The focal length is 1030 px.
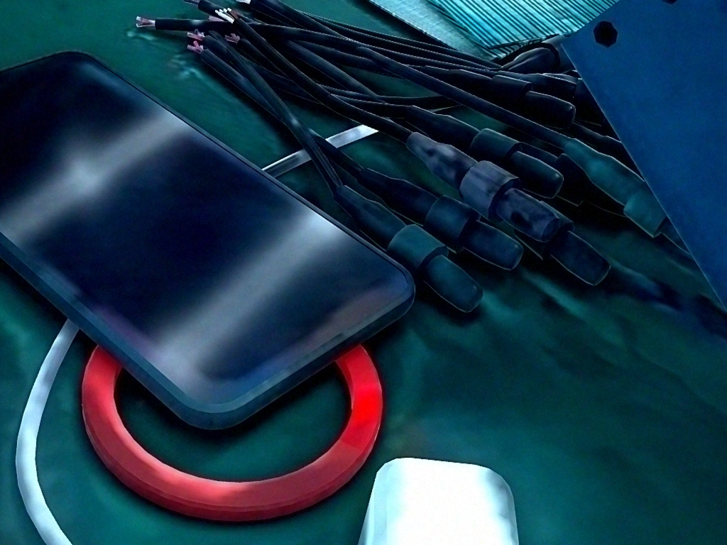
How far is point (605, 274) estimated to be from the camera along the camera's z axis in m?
0.30

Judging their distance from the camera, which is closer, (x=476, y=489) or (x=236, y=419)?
(x=476, y=489)

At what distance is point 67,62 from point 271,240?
112 millimetres

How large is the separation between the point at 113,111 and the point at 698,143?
189mm

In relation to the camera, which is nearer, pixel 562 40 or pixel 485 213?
pixel 485 213

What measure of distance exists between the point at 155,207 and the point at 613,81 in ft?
0.44

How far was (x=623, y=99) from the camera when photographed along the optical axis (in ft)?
0.71

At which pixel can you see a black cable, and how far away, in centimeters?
(478, 184), 29.2 centimeters

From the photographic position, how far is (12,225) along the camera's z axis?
27.6 cm

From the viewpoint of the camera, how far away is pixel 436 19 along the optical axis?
41.3 cm

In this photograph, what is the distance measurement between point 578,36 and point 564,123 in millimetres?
122

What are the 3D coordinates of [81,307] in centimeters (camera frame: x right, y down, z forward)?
(-7.0, 0.9, 25.4)

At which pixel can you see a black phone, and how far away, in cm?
[172,309], 25.9 cm

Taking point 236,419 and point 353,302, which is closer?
point 236,419

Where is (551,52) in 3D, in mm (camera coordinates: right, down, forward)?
(71, -83, 386)

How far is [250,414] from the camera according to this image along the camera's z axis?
9.52 inches

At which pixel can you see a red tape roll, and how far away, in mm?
[361,433], 248 mm

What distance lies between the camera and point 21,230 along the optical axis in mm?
274

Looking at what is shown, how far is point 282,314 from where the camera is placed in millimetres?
263

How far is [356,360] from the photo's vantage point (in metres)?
0.27
